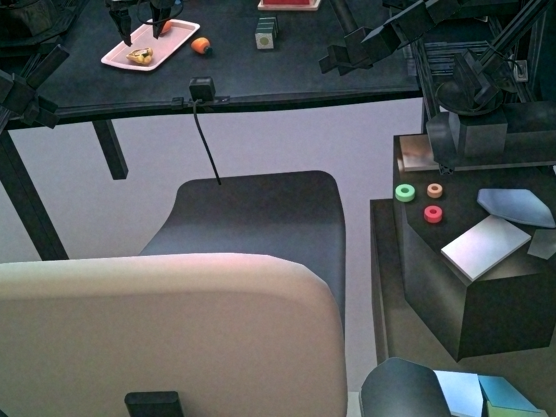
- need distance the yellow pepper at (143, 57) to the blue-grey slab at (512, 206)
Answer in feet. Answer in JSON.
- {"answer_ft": 2.7}
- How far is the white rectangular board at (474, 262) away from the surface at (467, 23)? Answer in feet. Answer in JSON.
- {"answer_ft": 1.9}
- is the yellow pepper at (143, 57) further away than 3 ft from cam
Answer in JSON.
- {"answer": true}
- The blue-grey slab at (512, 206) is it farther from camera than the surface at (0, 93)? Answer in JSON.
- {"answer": true}
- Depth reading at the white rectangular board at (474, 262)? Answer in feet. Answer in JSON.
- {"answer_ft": 3.7}
